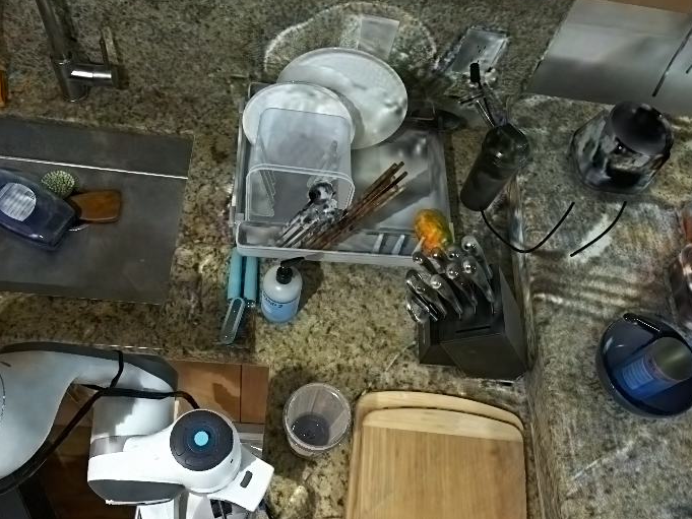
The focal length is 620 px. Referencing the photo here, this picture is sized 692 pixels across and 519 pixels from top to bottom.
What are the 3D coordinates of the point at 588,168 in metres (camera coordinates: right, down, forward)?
(0.490, -0.184, 1.242)

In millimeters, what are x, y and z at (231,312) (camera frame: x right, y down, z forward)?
(-202, 93, 1094)

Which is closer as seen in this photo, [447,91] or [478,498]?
[478,498]

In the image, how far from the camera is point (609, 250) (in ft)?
3.935

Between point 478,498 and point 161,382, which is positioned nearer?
point 161,382

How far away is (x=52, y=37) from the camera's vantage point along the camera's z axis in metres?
1.172

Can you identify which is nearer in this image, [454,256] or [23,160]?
[454,256]

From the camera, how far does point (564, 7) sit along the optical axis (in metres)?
1.159

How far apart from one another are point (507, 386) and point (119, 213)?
2.958ft

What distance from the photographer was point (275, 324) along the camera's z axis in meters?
1.145

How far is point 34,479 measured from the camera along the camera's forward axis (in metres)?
1.666

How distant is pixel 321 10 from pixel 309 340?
0.625 metres

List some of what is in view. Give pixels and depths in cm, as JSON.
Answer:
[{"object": "silver utensil", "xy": [323, 188], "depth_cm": 104.0}, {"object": "blue dish soap bottle", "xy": [5, 188], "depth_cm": 128.4}]

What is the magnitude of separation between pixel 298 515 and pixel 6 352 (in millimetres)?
566

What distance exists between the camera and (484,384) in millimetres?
1152

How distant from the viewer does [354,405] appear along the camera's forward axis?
1.096 m

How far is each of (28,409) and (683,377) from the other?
2.949 ft

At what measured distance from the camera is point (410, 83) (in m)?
1.342
